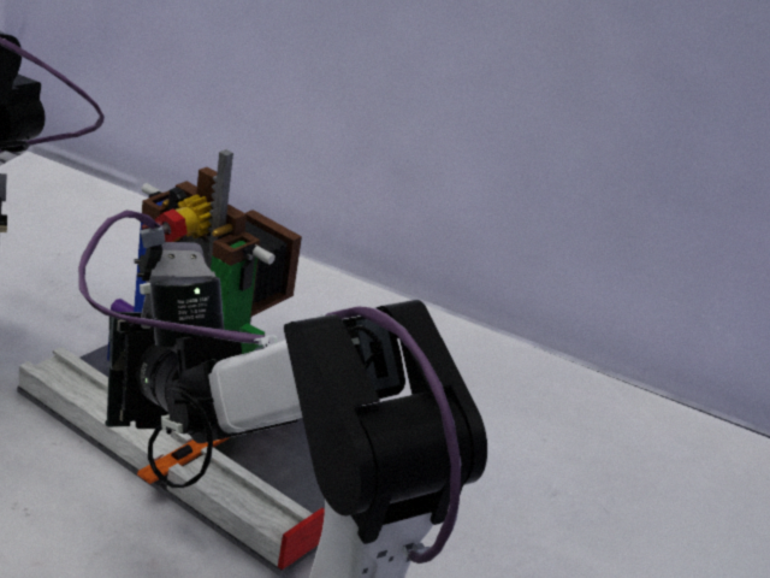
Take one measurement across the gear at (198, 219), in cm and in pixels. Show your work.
True size ≈ 4.0 cm
Edges: (189, 197), (205, 234)
Size in the image = √((205 − 189)² + (234 − 197)²) = 40 px
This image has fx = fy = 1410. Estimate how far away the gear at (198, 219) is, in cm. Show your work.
Depth = focal length × true size ÷ size in the image = 1410 × 4.0 ÷ 40 = 141.0 cm
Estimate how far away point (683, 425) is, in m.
1.632
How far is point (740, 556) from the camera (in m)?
1.448
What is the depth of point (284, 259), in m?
1.512
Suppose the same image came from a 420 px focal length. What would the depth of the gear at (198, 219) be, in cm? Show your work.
Depth = focal length × true size ÷ size in the image = 420 × 4.0 ÷ 40 = 42.0 cm
